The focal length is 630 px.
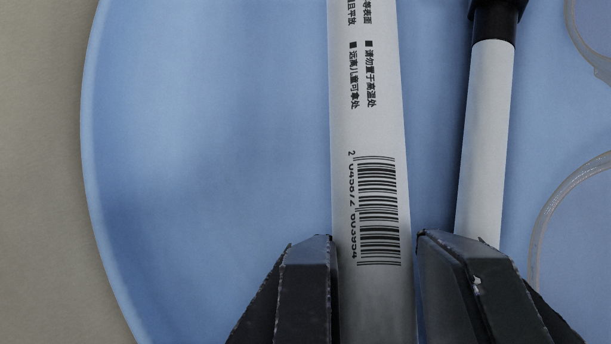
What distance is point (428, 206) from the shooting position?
0.451 feet

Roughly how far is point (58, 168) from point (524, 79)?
0.364 feet

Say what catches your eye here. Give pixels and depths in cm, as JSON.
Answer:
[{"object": "white marker", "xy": [483, 99], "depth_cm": 13.4}]

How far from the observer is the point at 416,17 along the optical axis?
152mm

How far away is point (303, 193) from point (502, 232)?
1.72 inches

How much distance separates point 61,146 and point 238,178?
45mm

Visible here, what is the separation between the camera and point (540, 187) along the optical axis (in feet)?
0.452

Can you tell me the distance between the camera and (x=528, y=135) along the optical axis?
142 millimetres

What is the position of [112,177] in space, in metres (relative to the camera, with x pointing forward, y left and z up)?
(0.125, 0.038, -0.001)

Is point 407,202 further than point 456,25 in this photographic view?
No

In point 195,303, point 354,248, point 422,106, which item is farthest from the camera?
point 422,106

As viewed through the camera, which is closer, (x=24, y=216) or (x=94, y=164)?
(x=94, y=164)

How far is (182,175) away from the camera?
137 mm

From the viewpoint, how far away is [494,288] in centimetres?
7.4

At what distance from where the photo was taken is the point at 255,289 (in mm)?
132

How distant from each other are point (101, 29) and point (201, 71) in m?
0.026

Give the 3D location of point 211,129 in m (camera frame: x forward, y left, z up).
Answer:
(0.144, 0.022, 0.010)

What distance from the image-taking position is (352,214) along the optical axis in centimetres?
10.4
